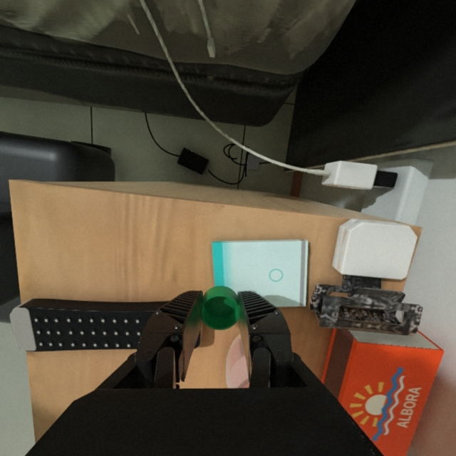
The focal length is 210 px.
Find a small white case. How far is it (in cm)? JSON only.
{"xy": [389, 246], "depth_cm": 18.5}
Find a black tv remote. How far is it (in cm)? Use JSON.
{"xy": [40, 330], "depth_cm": 20.8}
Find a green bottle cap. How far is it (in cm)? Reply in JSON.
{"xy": [223, 310], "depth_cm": 17.6}
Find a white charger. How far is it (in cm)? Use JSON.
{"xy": [354, 179], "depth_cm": 24.5}
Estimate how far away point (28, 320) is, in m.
0.206
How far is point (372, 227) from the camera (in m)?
0.181
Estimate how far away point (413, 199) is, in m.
0.238
